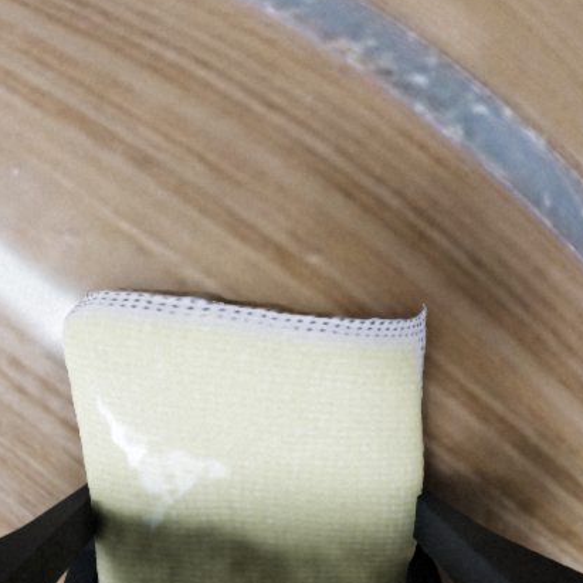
**Question:** I want to know how far the yellow sponge at pixel (260, 446) is from the spot at pixel (500, 284).
**Answer:** 73 millimeters

**Question:** Please compare the spot at pixel (500, 284) and the yellow sponge at pixel (260, 446) and say which is nearer to the camera.
**Answer:** the yellow sponge at pixel (260, 446)

**Question:** Given 80 millimeters, is the spot at pixel (450, 131) nearer the camera than that?
**Answer:** no

